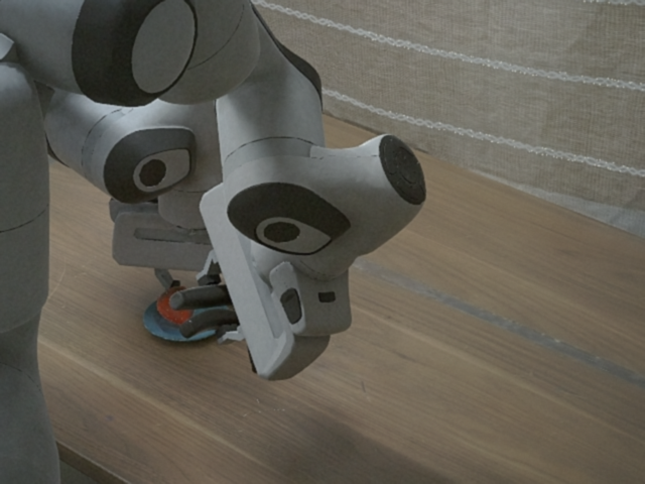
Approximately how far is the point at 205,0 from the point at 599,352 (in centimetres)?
85.1

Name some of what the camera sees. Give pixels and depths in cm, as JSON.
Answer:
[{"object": "hand grip exerciser", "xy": [217, 295], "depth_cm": 179.4}]

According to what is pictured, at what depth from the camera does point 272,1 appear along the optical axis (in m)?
2.472

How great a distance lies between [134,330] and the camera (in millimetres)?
2075

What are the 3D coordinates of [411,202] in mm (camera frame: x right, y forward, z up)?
(79, 1605, 35)

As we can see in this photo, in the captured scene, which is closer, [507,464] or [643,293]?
[507,464]

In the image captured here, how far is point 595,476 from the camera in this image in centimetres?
183.6

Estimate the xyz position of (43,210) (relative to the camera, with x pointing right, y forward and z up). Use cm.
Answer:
(-19.4, 125.9, 2.2)

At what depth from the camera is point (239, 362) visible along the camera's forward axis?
2.017m

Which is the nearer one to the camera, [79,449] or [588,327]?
[79,449]

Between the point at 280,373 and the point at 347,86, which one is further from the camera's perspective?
the point at 347,86

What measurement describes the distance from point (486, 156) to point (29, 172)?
120.4 cm

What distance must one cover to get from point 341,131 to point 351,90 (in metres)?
0.062

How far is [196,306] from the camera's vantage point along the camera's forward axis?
1777mm

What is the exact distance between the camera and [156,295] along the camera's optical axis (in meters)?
2.136

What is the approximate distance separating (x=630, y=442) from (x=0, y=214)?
2.892 feet

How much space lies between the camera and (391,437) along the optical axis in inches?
74.68

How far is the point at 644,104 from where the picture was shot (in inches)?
84.97
